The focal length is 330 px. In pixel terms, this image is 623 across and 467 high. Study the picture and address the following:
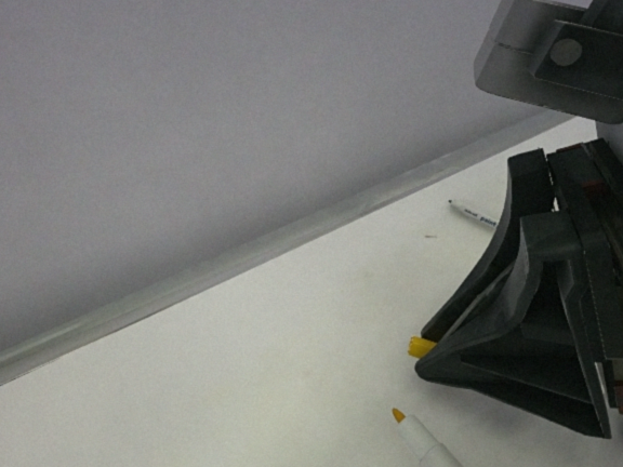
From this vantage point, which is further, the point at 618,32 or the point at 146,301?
the point at 146,301

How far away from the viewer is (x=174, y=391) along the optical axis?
9.39 inches

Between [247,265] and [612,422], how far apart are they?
1.007 ft

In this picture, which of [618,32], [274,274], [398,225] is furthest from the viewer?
[398,225]

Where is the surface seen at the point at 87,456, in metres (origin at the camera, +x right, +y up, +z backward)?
(-0.150, -0.149, -0.209)

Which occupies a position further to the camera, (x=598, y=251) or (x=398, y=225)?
(x=398, y=225)

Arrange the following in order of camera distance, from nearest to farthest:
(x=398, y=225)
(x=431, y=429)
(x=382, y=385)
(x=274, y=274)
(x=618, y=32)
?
1. (x=618, y=32)
2. (x=431, y=429)
3. (x=382, y=385)
4. (x=274, y=274)
5. (x=398, y=225)

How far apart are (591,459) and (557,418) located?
7.6cm

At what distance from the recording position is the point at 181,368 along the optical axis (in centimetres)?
25.3

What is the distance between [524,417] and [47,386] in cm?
34.8

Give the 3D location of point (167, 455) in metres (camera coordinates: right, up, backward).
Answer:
(-0.094, -0.144, -0.205)

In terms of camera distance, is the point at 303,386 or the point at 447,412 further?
the point at 303,386

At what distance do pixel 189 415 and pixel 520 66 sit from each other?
260 millimetres

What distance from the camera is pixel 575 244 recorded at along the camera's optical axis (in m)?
0.090

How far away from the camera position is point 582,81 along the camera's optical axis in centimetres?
7.7

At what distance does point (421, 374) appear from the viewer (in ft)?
0.608

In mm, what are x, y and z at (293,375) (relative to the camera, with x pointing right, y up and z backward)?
(-14, -106, -238)

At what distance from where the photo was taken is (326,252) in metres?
0.341

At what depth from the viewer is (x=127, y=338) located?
0.926 feet

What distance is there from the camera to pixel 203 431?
214 millimetres

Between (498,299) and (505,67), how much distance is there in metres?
0.088

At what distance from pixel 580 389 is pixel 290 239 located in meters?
0.292

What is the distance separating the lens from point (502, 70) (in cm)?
9.2
